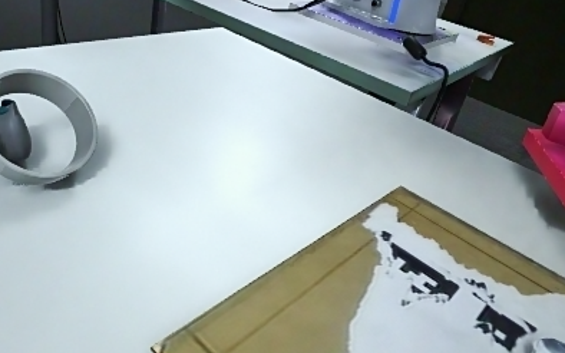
Checking the pink block at (562,167) against the point at (383,274), the farther from the camera turns out to be the pink block at (562,167).
Straight-line distance, the pink block at (562,167) to the point at (557,293): 131 mm.
The distance separating the point at (505,330) and the point at (562,135) is roughly 254 mm.
The point at (207,323) has a depth from the camera of 278 mm.
Looking through the camera, the point at (557,293) is about 395 mm away.
The point at (505,330) sits 345 mm from the camera.
